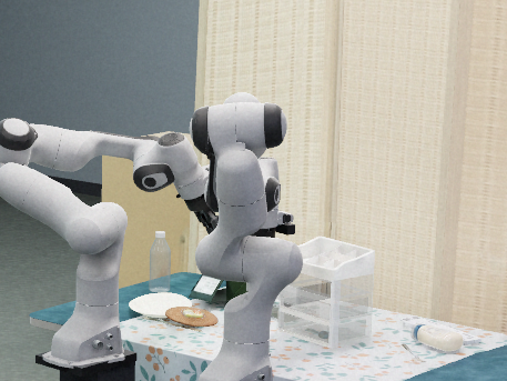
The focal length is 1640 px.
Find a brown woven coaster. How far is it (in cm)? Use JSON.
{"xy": [212, 318], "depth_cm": 466.1}
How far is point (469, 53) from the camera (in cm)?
453.6
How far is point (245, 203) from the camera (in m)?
3.711
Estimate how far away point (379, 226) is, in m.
4.874
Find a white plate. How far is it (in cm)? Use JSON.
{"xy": [148, 301], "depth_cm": 485.0}
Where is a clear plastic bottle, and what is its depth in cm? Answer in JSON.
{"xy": [163, 251], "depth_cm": 495.7}
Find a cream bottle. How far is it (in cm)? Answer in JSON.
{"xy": [419, 333], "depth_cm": 443.3}
